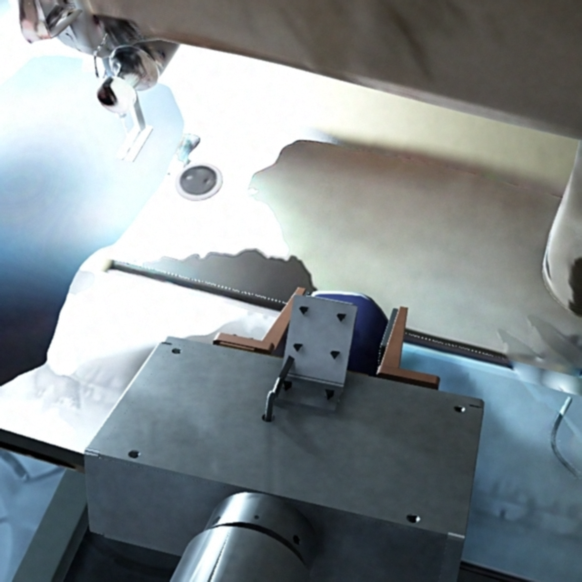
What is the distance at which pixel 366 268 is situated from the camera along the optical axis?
535 millimetres

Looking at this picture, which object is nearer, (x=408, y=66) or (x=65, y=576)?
(x=408, y=66)

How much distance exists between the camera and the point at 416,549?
332mm

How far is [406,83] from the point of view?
0.416 m

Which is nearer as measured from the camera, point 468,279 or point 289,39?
point 289,39

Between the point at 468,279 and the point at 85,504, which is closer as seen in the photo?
the point at 468,279

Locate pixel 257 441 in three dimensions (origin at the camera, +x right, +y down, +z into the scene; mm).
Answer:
(-13, 58, 361)

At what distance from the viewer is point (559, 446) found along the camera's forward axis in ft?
1.541

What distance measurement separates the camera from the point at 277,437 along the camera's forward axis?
364 millimetres

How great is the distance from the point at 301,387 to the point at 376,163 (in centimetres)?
22.8

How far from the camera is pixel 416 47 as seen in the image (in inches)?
15.62

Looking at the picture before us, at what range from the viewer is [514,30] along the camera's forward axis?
372 millimetres

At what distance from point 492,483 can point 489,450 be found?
17mm

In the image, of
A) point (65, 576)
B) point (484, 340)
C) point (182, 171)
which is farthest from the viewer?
point (65, 576)

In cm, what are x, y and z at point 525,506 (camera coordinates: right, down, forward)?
(11.4, 10.4, 45.4)

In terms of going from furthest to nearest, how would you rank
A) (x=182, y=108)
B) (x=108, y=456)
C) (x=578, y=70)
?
(x=182, y=108) > (x=578, y=70) > (x=108, y=456)

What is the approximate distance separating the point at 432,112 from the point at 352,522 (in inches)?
13.19

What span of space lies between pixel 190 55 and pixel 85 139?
4.04 inches

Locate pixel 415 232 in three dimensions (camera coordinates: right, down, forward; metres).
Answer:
(0.072, -0.034, 0.546)

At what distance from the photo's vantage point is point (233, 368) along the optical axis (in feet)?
1.315

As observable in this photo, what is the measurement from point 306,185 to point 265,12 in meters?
0.169

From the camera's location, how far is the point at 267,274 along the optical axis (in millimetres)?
537

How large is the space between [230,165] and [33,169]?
121mm
